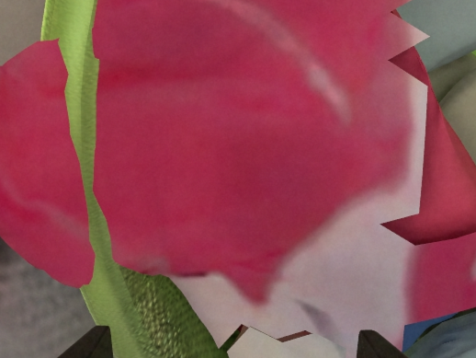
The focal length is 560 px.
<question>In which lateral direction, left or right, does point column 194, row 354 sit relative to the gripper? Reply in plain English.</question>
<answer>To line up with point column 194, row 354, the gripper must shift left.</answer>
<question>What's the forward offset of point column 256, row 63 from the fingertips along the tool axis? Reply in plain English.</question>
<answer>The remaining forward travel before the fingers are even with point column 256, row 63 is 12.5 centimetres.</answer>
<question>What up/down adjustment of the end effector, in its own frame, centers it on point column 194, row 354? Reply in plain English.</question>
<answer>The gripper's vertical error to point column 194, row 354, expressed in its own frame, is 10.9 centimetres down.</answer>
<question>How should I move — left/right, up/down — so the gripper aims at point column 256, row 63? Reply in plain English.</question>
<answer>Relative to where the gripper currently aims, point column 256, row 63 lies 1.0 centimetres to the right and 2.7 centimetres up.</answer>
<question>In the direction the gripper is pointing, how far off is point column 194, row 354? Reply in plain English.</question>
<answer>The approach-axis offset between the TCP and point column 194, row 354 is 11.6 centimetres.</answer>
